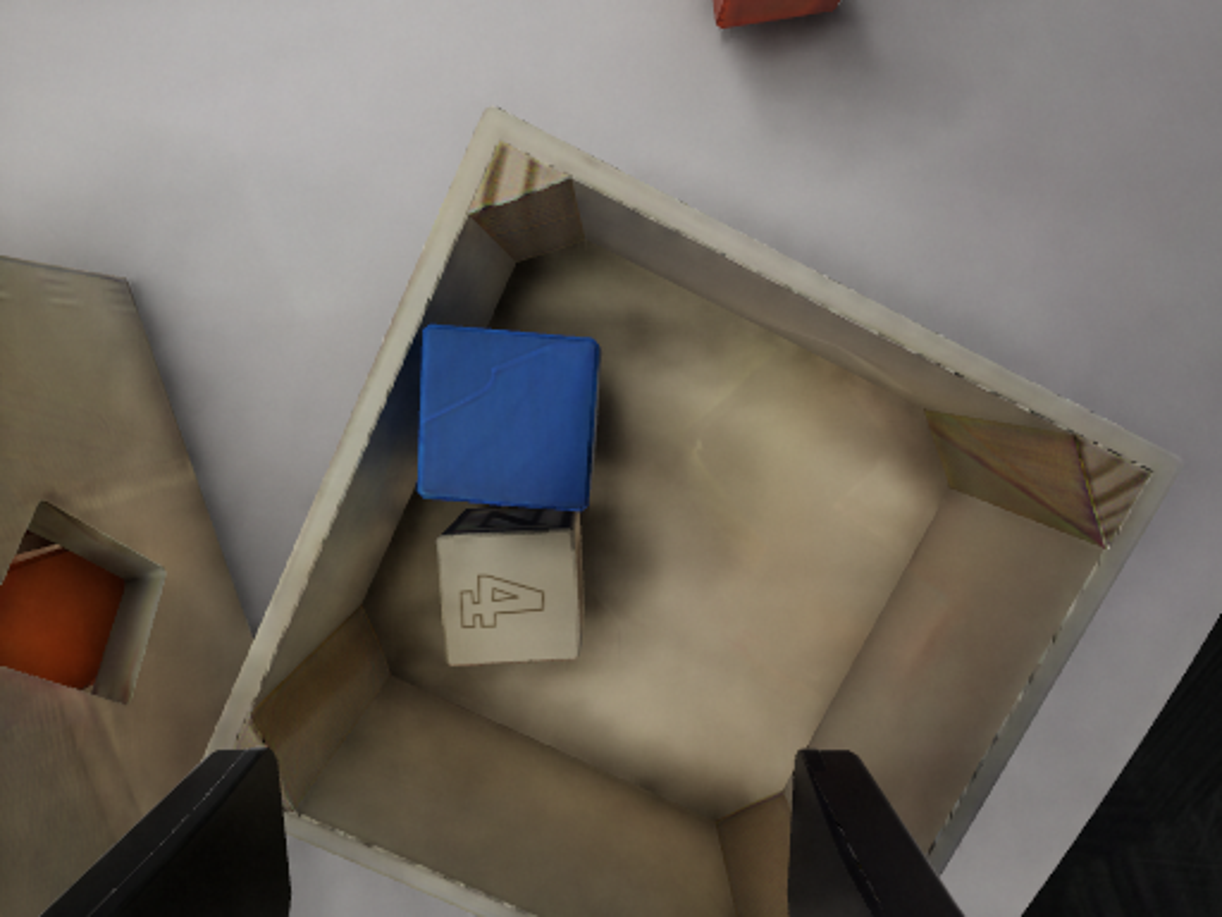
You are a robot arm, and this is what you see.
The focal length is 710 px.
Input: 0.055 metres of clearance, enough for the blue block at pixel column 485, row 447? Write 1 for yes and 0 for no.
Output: 1
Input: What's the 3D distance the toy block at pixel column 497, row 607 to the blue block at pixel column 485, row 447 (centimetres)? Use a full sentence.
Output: A string stretched from the toy block at pixel column 497, row 607 to the blue block at pixel column 485, row 447 would measure 4.8 centimetres.
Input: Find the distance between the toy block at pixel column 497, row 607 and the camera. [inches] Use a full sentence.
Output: Measured from the camera, the toy block at pixel column 497, row 607 is 6.0 inches away.
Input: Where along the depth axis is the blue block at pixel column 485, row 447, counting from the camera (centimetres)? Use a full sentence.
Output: The distance from the camera to the blue block at pixel column 485, row 447 is 11.9 centimetres.
